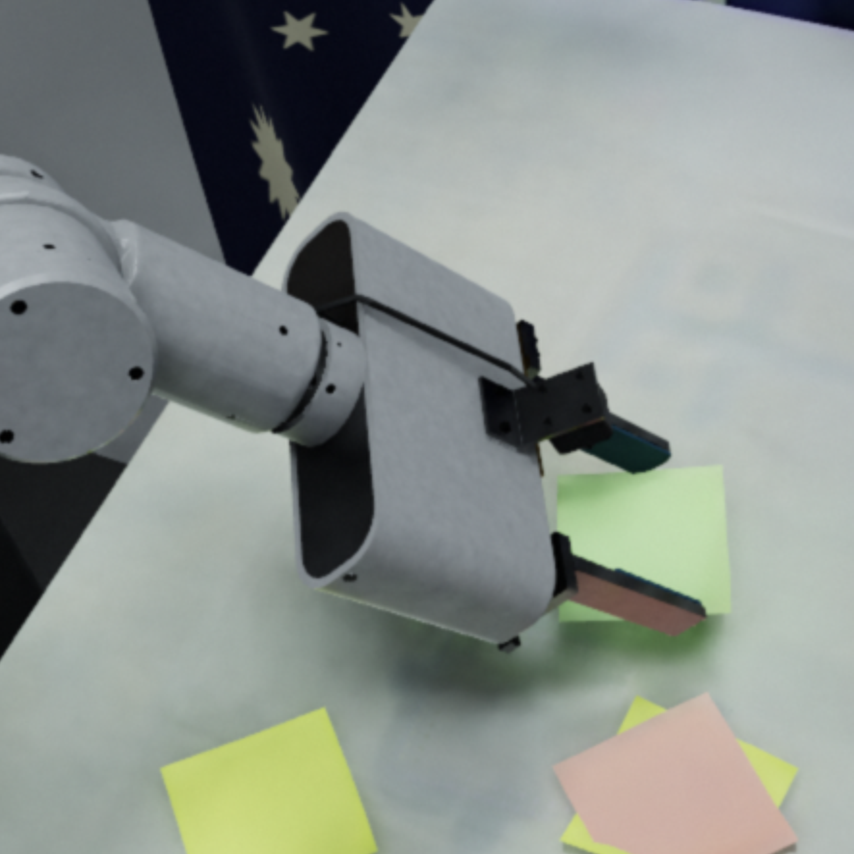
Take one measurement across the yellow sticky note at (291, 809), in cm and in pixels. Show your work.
True size ≈ 7.6 cm
Endpoints: (185, 849), (354, 786)
Apparent size = √((354 − 185)² + (849 − 786)²) = 180 px
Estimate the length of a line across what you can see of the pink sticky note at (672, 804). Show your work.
True size ≈ 7.5 cm
Endpoints: (598, 842), (751, 764)
Apparent size = √((751 − 598)² + (842 − 764)²) = 172 px
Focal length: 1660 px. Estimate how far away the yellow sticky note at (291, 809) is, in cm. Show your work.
Distance = focal length × true size ÷ apparent size = 1660 × 7.6 ÷ 180 = 70.1 cm
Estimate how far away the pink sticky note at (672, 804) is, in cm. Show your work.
Distance = focal length × true size ÷ apparent size = 1660 × 7.5 ÷ 172 = 72.4 cm
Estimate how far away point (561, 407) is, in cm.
64.5
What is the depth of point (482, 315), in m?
0.679
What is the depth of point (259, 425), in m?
0.592
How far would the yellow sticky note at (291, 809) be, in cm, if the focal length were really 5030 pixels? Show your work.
Distance = focal length × true size ÷ apparent size = 5030 × 7.6 ÷ 180 = 212.4 cm
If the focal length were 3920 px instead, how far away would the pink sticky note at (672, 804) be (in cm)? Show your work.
Distance = focal length × true size ÷ apparent size = 3920 × 7.5 ÷ 172 = 170.9 cm
